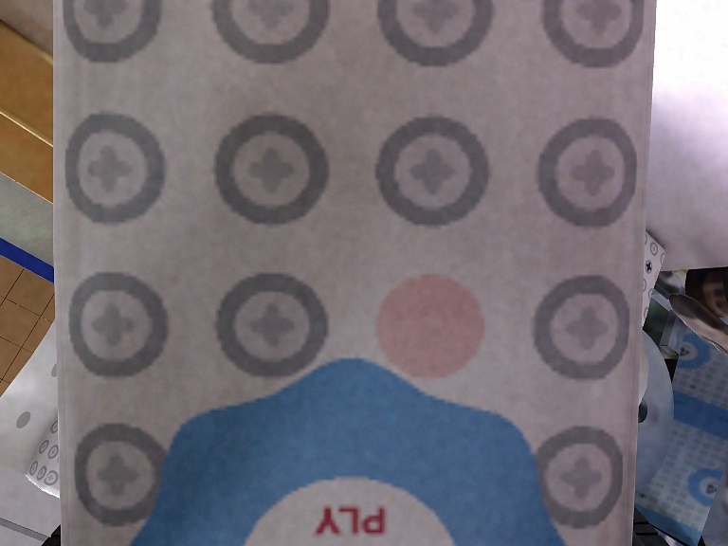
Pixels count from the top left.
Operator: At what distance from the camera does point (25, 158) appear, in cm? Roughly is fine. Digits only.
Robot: 127
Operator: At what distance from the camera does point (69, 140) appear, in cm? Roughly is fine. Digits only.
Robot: 10
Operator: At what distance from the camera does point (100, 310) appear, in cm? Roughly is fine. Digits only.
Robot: 10
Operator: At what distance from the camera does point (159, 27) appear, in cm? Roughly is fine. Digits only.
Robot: 10
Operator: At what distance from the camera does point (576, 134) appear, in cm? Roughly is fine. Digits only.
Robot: 10
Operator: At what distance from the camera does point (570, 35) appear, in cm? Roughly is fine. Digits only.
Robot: 10
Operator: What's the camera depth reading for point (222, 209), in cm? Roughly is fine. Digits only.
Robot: 10
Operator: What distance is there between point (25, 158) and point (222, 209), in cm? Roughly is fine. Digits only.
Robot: 131
